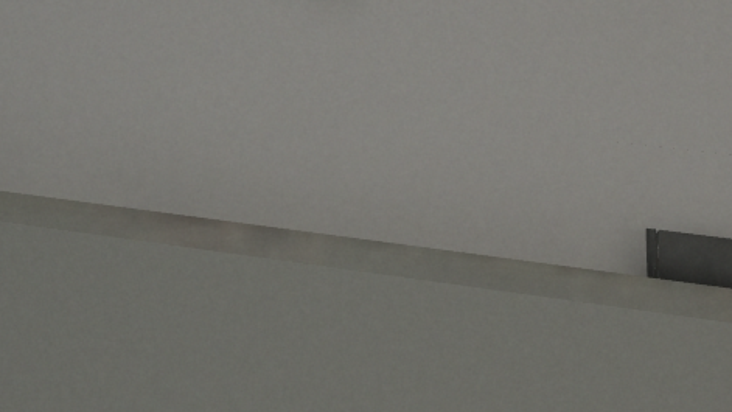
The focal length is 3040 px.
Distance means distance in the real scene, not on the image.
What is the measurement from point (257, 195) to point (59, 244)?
25.9cm

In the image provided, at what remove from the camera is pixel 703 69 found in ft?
10.975

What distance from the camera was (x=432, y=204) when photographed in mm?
3589

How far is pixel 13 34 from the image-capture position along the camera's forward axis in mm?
3825

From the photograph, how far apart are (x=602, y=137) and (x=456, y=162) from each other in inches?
7.83

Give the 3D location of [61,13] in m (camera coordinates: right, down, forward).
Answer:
(-0.376, -0.238, 3.774)

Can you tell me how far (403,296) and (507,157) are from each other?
201 millimetres

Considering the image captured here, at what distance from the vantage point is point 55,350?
3.834m

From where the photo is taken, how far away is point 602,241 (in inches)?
137.29

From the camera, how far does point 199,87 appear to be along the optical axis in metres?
3.705

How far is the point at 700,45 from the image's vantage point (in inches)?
131.39

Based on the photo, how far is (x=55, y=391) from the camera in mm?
3858

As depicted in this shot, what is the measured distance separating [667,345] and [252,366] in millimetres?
565

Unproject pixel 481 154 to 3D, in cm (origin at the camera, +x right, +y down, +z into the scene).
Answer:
(13.3, -6.0, 353.1)

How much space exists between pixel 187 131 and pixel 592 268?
0.558m

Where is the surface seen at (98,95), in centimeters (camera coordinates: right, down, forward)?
(-33.1, -13.7, 378.8)

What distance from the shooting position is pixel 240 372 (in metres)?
3.695

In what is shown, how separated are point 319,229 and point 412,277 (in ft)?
0.673
